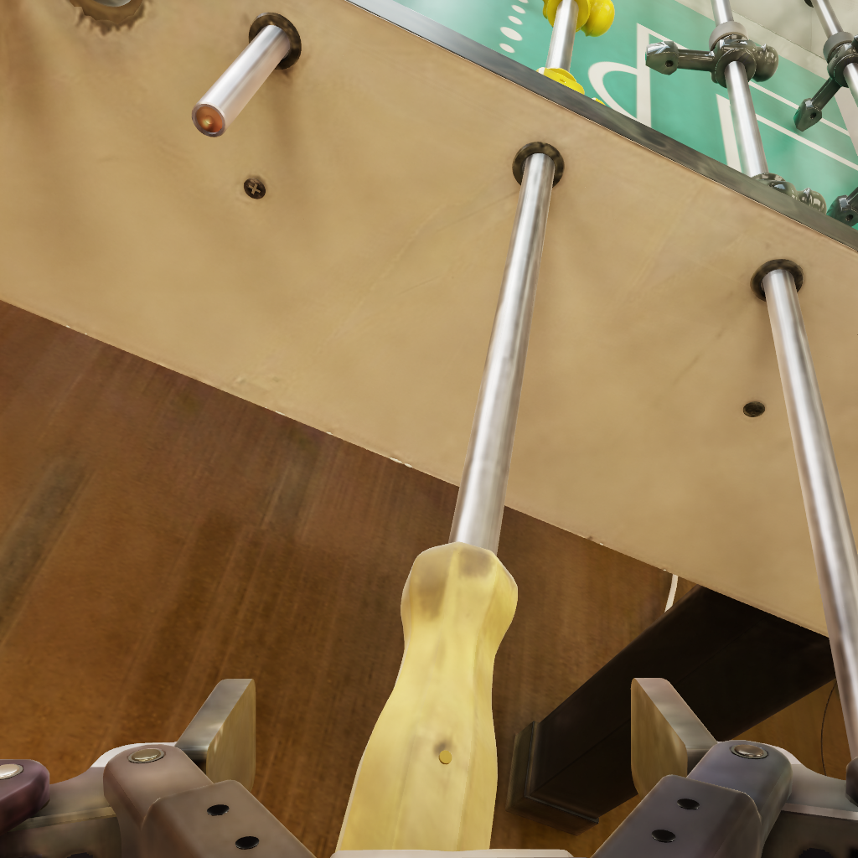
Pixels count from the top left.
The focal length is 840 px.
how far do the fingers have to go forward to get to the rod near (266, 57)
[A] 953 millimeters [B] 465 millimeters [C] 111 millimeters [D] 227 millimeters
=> D
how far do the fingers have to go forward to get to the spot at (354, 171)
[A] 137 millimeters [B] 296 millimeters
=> B
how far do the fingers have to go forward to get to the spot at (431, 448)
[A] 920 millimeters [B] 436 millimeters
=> B
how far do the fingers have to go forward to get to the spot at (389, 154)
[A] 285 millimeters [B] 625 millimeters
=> A
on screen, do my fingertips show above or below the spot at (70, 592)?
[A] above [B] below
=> B
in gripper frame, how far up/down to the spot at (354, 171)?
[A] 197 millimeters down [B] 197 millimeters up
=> B
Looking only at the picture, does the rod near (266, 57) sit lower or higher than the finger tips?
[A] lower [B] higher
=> B
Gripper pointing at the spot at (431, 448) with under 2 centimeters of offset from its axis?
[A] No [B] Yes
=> A
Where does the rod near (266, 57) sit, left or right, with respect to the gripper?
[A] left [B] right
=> A
